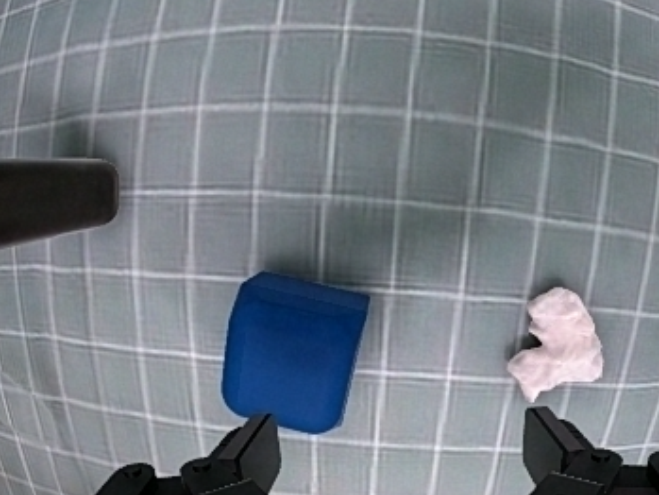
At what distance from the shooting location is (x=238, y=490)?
0.080 m

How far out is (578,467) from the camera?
8.2 centimetres

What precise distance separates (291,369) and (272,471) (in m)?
0.061

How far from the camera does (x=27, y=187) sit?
17.5 cm

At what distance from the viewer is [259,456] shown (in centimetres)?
12.1

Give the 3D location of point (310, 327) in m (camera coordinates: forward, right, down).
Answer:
(0.188, -0.008, 0.034)

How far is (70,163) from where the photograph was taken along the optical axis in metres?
0.211

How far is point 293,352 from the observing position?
7.39 inches

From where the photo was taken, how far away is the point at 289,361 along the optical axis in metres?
0.188

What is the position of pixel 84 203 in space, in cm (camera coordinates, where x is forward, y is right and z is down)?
(21.8, -13.4, -2.9)

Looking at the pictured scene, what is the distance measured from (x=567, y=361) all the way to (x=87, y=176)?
278 millimetres

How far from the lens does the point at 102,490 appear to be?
87mm
